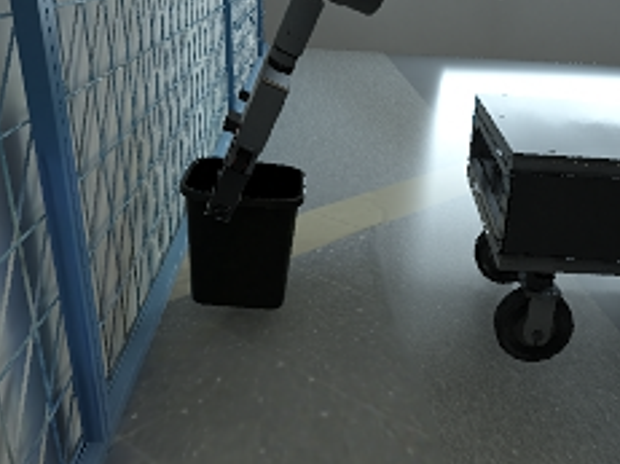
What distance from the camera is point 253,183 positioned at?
1411 mm

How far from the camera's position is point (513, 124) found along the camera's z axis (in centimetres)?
112.3

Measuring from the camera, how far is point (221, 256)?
4.143 ft

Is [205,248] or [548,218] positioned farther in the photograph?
[205,248]

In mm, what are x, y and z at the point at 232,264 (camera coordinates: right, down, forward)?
(-140, 60, 1270)

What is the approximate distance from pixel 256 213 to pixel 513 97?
1.932 ft

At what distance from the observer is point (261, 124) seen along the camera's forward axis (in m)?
1.056

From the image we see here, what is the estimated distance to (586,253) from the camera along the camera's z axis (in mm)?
983

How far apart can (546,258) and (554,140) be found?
0.187 metres

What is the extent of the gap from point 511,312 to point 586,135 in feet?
1.053

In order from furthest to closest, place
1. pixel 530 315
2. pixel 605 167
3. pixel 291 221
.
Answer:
pixel 291 221 > pixel 530 315 > pixel 605 167

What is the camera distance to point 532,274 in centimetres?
109.8

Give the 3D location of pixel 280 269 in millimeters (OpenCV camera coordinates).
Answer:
(-54, 71, 1280)

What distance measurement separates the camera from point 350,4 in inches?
41.18

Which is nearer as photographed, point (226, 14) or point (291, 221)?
point (291, 221)

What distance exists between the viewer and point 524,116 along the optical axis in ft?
3.908

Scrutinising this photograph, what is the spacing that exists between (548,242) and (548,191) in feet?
0.267

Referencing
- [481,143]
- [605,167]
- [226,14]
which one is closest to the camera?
[605,167]

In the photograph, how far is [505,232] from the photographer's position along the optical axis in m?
0.989

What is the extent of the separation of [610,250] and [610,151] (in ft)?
0.493

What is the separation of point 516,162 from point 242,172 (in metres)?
0.433

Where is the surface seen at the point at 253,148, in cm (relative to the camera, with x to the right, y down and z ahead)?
(-8.5, -12.8, 107.9)
